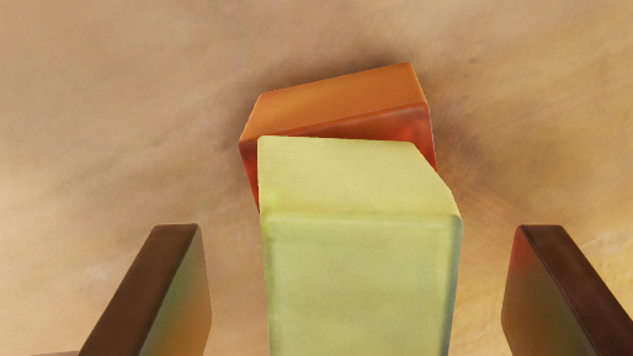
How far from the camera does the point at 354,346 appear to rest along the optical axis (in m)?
0.085

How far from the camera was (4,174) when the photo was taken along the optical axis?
0.139 m

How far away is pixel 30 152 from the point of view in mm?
136

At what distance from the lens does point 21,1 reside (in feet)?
0.389

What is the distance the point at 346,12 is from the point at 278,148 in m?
0.042

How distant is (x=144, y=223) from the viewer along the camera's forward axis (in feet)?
0.474

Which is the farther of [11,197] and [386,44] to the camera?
[11,197]

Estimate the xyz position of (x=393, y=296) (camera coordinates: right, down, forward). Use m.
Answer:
(0.011, 0.017, 0.079)

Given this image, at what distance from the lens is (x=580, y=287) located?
6.9cm

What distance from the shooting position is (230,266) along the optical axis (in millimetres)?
150

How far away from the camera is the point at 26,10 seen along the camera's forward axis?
0.119m

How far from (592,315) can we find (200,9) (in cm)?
9.7

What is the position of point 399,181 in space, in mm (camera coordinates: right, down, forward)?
(13, 1, 83)

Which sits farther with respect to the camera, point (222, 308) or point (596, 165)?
point (222, 308)

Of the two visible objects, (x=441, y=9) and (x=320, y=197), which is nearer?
(x=320, y=197)

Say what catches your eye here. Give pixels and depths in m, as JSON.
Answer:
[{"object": "yellow box", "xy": [357, 216], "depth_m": 0.074}]

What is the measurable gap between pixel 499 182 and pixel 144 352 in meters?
0.101

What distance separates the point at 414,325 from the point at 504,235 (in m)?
0.072
